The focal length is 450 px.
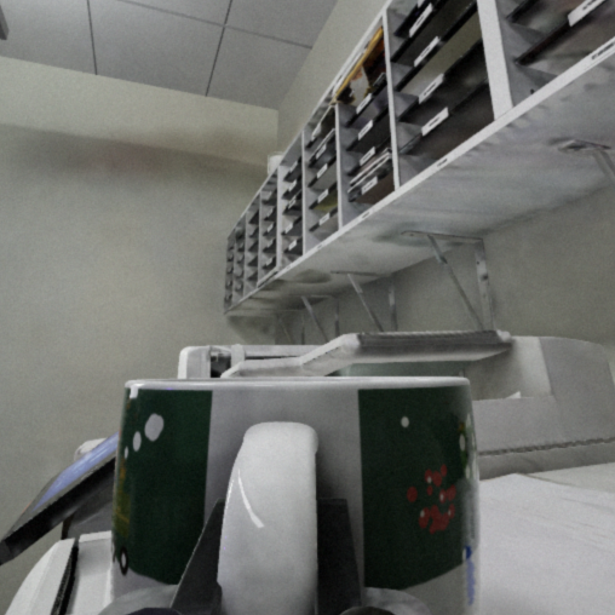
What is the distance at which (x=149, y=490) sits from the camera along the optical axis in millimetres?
126

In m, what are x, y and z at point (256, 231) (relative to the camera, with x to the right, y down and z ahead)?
(-0.208, -0.347, 1.846)

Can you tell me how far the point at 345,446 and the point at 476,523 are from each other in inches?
2.10

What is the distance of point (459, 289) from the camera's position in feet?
3.162

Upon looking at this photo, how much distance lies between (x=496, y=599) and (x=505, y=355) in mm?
419

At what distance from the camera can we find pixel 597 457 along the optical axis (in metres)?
0.545

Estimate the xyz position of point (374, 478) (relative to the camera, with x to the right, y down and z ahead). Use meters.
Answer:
(0.016, 0.037, 0.117)

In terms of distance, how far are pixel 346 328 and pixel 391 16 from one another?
108.1 cm

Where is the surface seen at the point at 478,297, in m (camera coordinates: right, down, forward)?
(0.387, -0.043, 1.018)

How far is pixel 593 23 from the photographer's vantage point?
0.443m

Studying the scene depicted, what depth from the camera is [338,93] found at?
989mm

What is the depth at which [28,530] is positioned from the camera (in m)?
0.471

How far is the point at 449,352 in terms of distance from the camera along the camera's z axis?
56.8cm

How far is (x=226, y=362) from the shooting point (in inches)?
30.64

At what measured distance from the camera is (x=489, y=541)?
31.0 centimetres

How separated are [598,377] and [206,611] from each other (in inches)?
24.56
